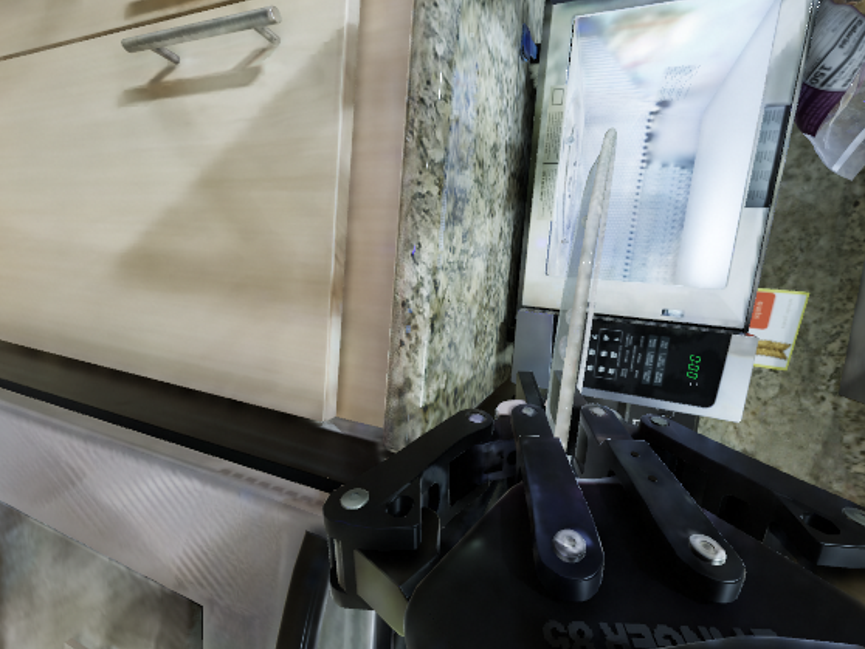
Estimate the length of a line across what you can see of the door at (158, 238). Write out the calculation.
Physical size ~ 37.7 cm
Edge pixels: (150, 377), (171, 20)
Apparent size = sqrt((171 - 150)**2 + (377 - 20)**2) = 358 px
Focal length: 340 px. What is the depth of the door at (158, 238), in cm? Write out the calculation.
Depth = focal length * physical size / apparent size = 340 * 37.7 / 358 = 35.8 cm
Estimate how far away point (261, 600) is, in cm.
24.2
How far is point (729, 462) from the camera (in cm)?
9.6
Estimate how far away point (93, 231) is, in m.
0.436
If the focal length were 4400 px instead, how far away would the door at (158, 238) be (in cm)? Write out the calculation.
Depth = focal length * physical size / apparent size = 4400 * 37.7 / 358 = 463.4 cm
